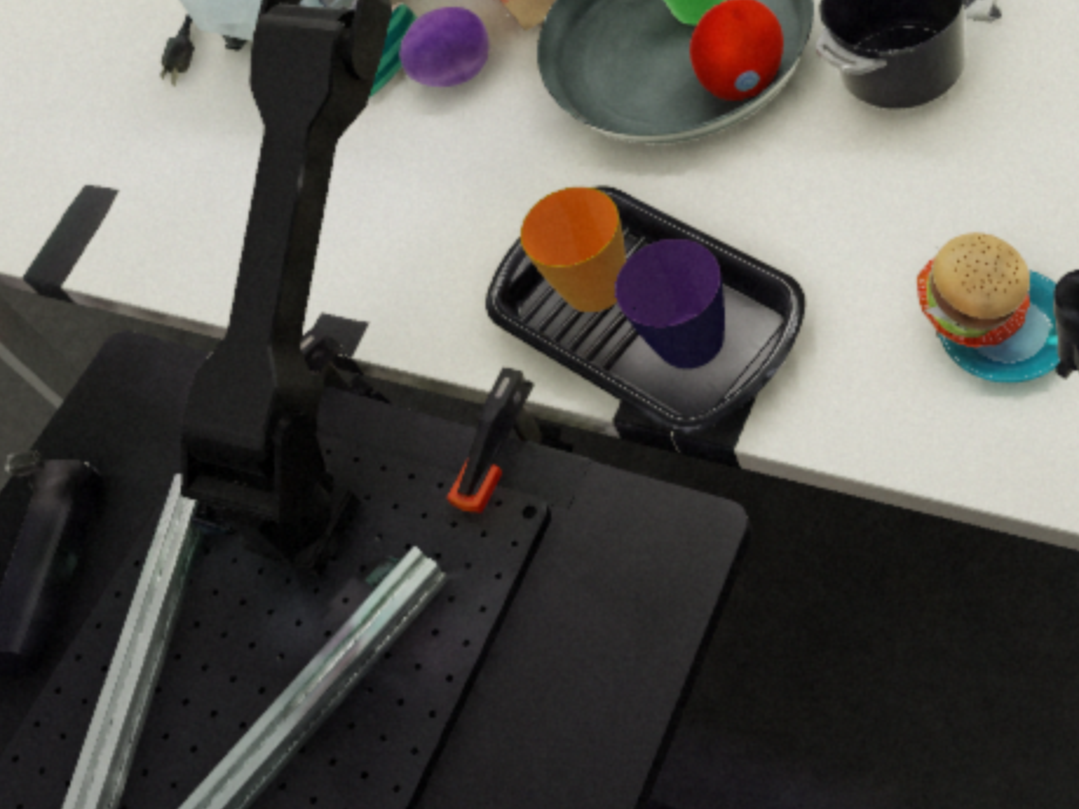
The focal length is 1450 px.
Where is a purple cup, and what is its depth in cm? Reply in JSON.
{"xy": [683, 306], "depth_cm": 112.3}
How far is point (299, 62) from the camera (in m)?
0.97
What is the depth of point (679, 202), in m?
1.21
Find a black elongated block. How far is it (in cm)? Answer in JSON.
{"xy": [1, 653], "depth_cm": 104.3}
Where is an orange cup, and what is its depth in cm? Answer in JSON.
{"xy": [566, 254], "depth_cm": 116.7}
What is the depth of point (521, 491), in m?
1.06
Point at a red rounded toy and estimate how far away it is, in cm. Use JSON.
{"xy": [744, 64], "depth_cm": 120.3}
